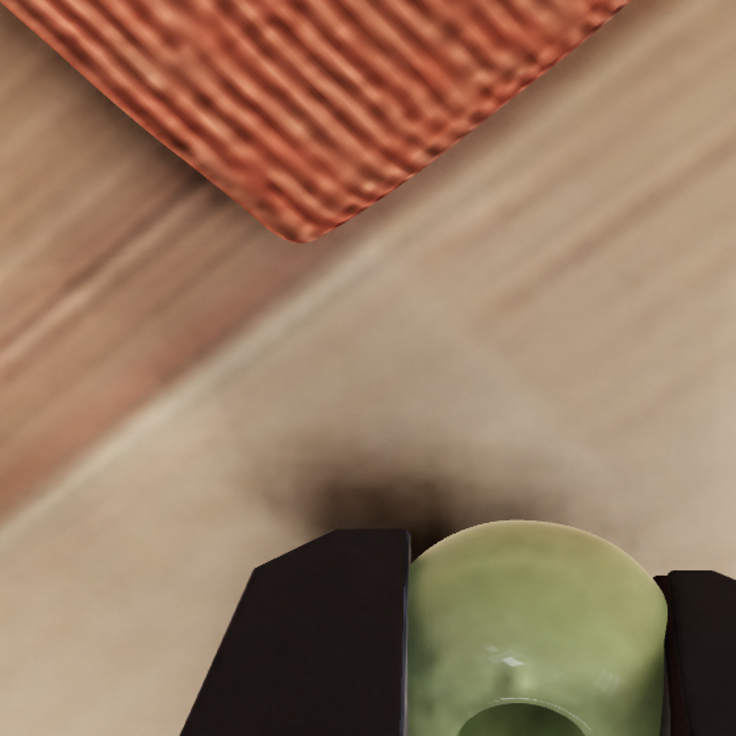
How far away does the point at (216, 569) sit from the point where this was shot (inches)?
5.4 inches.
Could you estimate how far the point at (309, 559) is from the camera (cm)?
Looks like 11.4 centimetres.
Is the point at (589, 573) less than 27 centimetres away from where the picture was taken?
yep
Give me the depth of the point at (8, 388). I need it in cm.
Depth: 12.8 centimetres.
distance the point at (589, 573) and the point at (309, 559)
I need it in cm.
Around 2.2 centimetres.
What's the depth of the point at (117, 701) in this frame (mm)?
148 millimetres or so.
